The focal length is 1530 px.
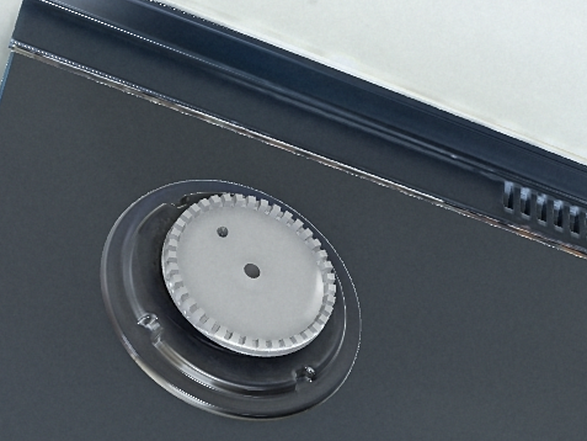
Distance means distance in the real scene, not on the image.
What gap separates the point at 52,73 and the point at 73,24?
43 millimetres

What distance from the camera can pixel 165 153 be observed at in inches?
33.95

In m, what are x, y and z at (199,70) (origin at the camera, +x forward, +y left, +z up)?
(0.910, 0.056, 0.089)

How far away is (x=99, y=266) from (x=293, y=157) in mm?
156

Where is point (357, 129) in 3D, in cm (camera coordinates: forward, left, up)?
(93.6, -3.9, 5.5)

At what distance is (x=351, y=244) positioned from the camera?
88.0cm

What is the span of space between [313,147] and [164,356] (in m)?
0.192

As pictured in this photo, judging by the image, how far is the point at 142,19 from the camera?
0.899m

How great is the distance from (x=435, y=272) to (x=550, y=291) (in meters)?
0.080

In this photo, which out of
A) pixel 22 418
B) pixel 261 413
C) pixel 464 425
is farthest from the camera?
pixel 464 425

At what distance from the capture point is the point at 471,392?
2.803 feet

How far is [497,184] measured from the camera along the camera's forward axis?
37.77 inches

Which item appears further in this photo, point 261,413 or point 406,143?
point 406,143

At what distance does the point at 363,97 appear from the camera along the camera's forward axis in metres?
0.933

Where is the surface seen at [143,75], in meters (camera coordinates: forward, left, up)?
(0.890, 0.087, 0.084)

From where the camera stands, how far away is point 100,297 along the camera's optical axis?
79.0 cm

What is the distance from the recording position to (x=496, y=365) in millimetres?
873

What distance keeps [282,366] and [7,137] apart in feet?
0.632

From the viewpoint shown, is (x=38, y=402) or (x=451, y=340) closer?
(x=38, y=402)

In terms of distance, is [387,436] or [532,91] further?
[532,91]

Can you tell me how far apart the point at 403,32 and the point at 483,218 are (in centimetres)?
12.8

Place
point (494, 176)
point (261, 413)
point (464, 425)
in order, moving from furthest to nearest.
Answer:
1. point (494, 176)
2. point (464, 425)
3. point (261, 413)

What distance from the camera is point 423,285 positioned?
2.905 ft
